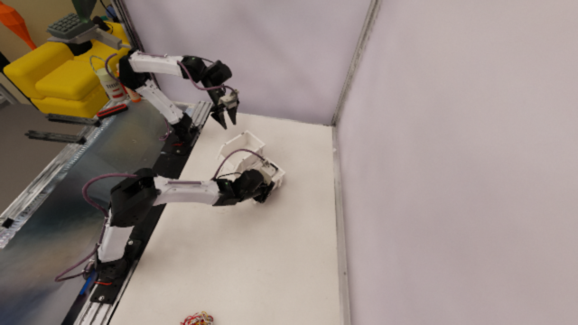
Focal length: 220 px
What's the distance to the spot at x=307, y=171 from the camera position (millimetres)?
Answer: 1086 millimeters.
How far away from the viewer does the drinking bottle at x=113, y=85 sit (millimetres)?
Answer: 1187 millimeters.
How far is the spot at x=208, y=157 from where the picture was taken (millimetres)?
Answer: 1081 millimeters.
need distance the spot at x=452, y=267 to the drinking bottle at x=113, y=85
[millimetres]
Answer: 1566 millimeters.
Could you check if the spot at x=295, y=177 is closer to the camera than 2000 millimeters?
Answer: Yes.
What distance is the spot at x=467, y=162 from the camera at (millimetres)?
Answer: 366 millimeters.
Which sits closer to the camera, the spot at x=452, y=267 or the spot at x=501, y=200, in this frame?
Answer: The spot at x=501, y=200.
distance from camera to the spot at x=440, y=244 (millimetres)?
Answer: 402 millimeters.
